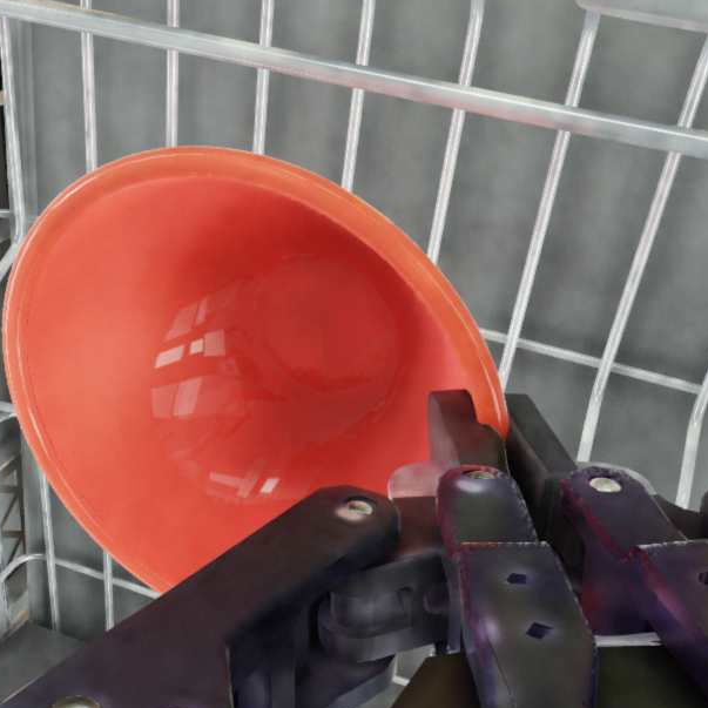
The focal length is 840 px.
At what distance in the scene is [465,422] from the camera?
149 millimetres

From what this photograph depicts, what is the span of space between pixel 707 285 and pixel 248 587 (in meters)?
0.216

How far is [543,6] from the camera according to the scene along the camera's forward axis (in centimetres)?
24.9

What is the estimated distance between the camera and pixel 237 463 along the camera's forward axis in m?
0.216

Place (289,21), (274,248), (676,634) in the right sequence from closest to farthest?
(676,634)
(274,248)
(289,21)

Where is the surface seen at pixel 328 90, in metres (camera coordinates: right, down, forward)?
(-0.009, -0.087, 0.278)

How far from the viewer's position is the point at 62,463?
0.193 m

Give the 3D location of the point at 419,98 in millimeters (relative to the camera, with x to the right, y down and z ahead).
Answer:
(14, -54, 176)

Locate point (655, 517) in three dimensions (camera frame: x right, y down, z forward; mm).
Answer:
(41, 22, 114)

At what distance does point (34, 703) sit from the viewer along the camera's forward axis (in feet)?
0.262

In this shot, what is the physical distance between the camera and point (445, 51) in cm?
26.2

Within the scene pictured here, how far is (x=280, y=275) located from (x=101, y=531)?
0.242 feet

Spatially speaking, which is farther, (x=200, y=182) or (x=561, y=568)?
(x=200, y=182)

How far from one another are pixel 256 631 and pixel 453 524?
30mm

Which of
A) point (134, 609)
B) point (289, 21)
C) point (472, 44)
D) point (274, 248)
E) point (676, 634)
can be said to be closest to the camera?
point (676, 634)

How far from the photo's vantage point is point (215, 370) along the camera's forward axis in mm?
218

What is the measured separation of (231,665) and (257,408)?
132mm

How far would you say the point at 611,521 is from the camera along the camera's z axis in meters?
0.113

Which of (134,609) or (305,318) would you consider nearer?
(305,318)

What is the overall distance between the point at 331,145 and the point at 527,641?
22.6 cm

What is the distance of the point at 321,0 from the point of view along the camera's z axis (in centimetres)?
26.7

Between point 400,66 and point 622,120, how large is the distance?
11.7cm

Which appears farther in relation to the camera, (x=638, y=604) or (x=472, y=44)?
(x=472, y=44)
